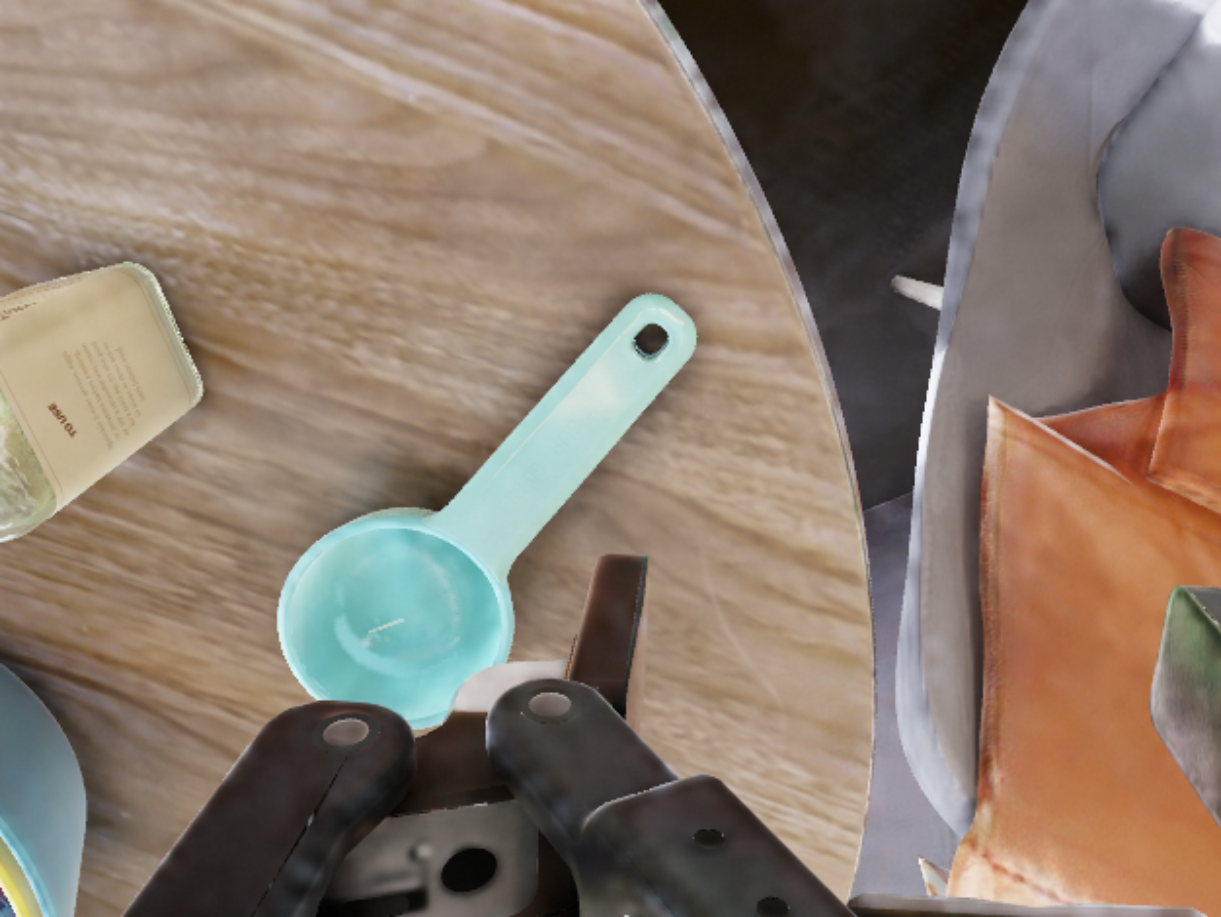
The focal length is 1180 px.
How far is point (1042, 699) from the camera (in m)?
0.704
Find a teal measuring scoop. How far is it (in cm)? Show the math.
Pixel: (439, 613)
Opposite edges: (312, 694), (696, 333)
Size in the image = sqrt((696 - 312)**2 + (694 - 333)**2) = 527 px
Real size ~ 14.6 cm
Depth = focal length * real size / size in the image = 1180 * 14.6 / 527 = 32.7 cm
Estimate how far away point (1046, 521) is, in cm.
76.6
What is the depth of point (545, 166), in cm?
30.4
